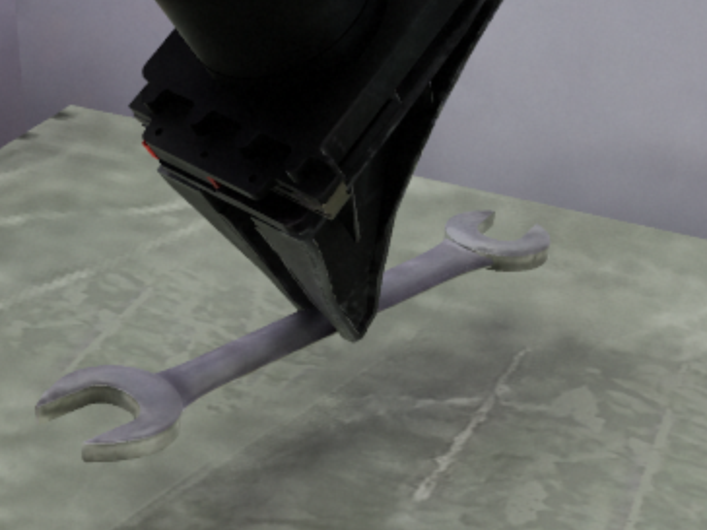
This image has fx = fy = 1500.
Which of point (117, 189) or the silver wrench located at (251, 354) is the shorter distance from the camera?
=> The nearer one is the silver wrench located at (251, 354).
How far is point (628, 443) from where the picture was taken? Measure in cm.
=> Roughly 51.4 cm.
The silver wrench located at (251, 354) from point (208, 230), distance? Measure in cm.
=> Estimated: 19.0 cm.
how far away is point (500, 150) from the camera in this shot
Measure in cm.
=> That's 67.3 cm.
